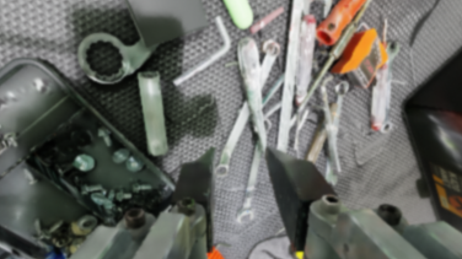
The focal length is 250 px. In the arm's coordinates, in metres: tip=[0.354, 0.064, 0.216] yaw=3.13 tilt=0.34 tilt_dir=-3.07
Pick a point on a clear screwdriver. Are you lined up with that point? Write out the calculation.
Clear screwdriver: pixel (305, 55)
Where the gripper would land: (188, 107)
Gap right in the picture ≈ 0.116 m
Gap up in the picture ≈ 0.041 m
Picture right, in the arm's axes = (cos(yaw), sin(yaw)) = (cos(3.13), sin(3.13)) = (-1.000, 0.012)
Picture up, in the arm's axes = (-sin(yaw), cos(yaw)) = (-0.012, -1.000)
Move = gap right * picture right + gap up * picture up = 0.116 * (-1.000, 0.012) + 0.041 * (-0.012, -1.000) = (-0.116, -0.040) m
Target = tip + move = (0.354, 0.064) + (-0.116, -0.040) = (0.238, 0.024) m
Distance to move = sqrt((-0.116)^2 + (-0.040)^2) = 0.123 m
Lined up (within 0.02 m)? 0.123 >= 0.02, so no
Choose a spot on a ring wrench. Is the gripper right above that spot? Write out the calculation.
Ring wrench: pixel (138, 57)
Where the gripper would land: (188, 107)
Gap right in the picture ≈ -0.040 m
Gap up in the picture ≈ 0.047 m
Picture right, in the arm's axes = (cos(yaw), sin(yaw)) = (cos(3.13), sin(3.13)) = (-1.000, 0.012)
Picture up, in the arm's axes = (-sin(yaw), cos(yaw)) = (-0.012, -1.000)
Move = gap right * picture right + gap up * picture up = -0.040 * (-1.000, 0.012) + 0.047 * (-0.012, -1.000) = (0.039, -0.047) m
Target = tip + move = (0.354, 0.064) + (0.039, -0.047) = (0.393, 0.017) m
Distance to move = sqrt(0.039^2 + (-0.047)^2) = 0.061 m
Lined up (within 0.02 m)? 0.061 >= 0.02, so no
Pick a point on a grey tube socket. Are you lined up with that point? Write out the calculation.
Grey tube socket: pixel (159, 146)
Where the gripper would land: (188, 107)
Gap right in the picture ≈ -0.033 m
Gap up in the picture ≈ -0.029 m
Picture right, in the arm's axes = (cos(yaw), sin(yaw)) = (cos(3.13), sin(3.13)) = (-1.000, 0.012)
Picture up, in the arm's axes = (-sin(yaw), cos(yaw)) = (-0.012, -1.000)
Move = gap right * picture right + gap up * picture up = -0.033 * (-1.000, 0.012) + (-0.029) * (-0.012, -1.000) = (0.033, 0.029) m
Target = tip + move = (0.354, 0.064) + (0.033, 0.029) = (0.387, 0.093) m
Distance to move = sqrt(0.033^2 + 0.029^2) = 0.044 m
Lined up (within 0.02 m)? 0.044 >= 0.02, so no
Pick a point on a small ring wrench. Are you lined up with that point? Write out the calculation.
Small ring wrench: pixel (229, 143)
Where the gripper would land: (188, 107)
Gap right in the picture ≈ 0.039 m
Gap up in the picture ≈ -0.041 m
Picture right, in the arm's axes = (cos(yaw), sin(yaw)) = (cos(3.13), sin(3.13)) = (-1.000, 0.012)
Picture up, in the arm's axes = (-sin(yaw), cos(yaw)) = (-0.012, -1.000)
Move = gap right * picture right + gap up * picture up = 0.039 * (-1.000, 0.012) + (-0.041) * (-0.012, -1.000) = (-0.039, 0.041) m
Target = tip + move = (0.354, 0.064) + (-0.039, 0.041) = (0.315, 0.105) m
Distance to move = sqrt((-0.039)^2 + 0.041^2) = 0.057 m
Lined up (within 0.02 m)? 0.057 >= 0.02, so no
